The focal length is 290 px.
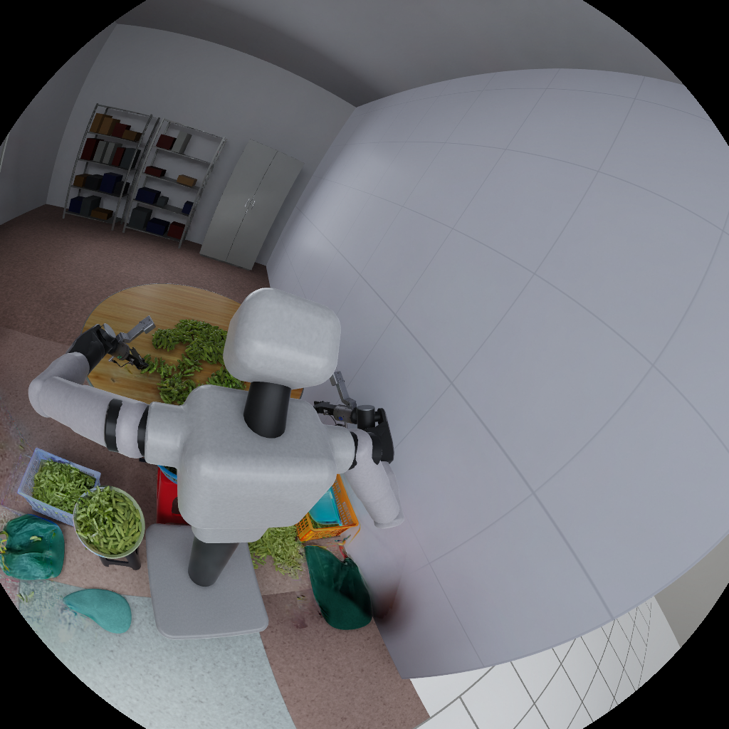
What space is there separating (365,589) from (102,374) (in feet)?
5.476

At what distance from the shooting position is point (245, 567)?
0.992 metres

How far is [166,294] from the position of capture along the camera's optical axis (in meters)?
1.379

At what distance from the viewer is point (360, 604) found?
1245 millimetres

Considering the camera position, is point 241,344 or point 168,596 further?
point 168,596

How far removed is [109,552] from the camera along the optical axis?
61.6 cm

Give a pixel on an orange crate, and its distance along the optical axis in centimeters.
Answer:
[311,532], 136.3 centimeters

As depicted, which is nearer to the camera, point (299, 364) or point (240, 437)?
point (299, 364)

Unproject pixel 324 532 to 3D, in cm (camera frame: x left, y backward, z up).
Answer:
(22.0, -143.3, -93.6)

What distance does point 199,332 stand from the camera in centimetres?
125.3

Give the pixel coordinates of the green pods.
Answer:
(112, 509)

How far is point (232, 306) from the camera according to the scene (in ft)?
5.519

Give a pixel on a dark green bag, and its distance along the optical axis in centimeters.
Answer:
(340, 606), 120.7 centimeters

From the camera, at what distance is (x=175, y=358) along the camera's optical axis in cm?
108.6

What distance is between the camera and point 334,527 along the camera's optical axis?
1412 mm

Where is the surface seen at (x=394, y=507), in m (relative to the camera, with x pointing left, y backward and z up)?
(-0.078, -0.692, -0.370)

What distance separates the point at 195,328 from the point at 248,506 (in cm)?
118.4

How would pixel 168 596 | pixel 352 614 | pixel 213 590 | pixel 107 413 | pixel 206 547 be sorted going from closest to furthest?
pixel 107 413 → pixel 206 547 → pixel 168 596 → pixel 213 590 → pixel 352 614

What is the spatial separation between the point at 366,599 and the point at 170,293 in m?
2.077

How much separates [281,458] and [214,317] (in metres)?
1.362
